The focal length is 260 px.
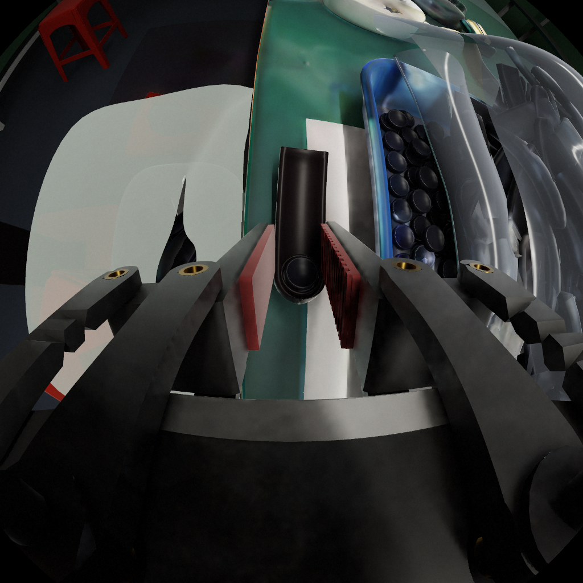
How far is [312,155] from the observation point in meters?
0.123

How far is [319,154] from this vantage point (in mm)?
122

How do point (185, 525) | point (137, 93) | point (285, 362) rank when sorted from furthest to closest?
point (137, 93), point (285, 362), point (185, 525)

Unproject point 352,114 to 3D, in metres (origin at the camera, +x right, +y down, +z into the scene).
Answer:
(0.043, -0.126, 0.151)

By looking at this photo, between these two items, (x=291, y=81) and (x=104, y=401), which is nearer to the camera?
(x=104, y=401)

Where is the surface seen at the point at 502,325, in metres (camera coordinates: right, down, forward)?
(0.111, 0.018, 0.103)

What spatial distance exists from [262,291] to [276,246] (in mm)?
53

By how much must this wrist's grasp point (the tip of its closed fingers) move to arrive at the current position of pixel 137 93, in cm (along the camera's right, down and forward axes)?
(-71.6, -89.7, 66.8)

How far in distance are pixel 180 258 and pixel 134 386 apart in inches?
8.34

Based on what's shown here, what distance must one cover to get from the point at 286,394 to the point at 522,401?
0.138 m

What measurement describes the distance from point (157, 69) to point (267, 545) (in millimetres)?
1504

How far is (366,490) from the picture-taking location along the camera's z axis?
15 millimetres

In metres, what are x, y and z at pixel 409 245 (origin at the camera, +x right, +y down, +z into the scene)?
(0.071, -0.028, 0.144)

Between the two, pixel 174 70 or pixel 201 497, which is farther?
pixel 174 70

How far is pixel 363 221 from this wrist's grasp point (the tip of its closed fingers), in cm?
5.2

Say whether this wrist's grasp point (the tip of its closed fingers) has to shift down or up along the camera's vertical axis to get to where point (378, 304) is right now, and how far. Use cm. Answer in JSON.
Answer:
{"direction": "down", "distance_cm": 2.4}

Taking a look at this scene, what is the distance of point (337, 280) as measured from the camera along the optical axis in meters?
0.073

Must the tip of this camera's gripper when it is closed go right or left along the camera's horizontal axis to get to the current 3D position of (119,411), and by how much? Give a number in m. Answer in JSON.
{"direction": "left", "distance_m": 0.017}

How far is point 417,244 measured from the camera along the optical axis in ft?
0.474

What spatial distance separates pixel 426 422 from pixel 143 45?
1768 mm

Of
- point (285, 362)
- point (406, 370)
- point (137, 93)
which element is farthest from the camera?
point (137, 93)

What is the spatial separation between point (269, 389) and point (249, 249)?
0.306 feet

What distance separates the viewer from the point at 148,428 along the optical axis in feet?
0.057

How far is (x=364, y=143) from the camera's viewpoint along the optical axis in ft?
0.491

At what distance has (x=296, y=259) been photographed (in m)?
0.121

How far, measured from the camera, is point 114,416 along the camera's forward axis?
0.016 metres
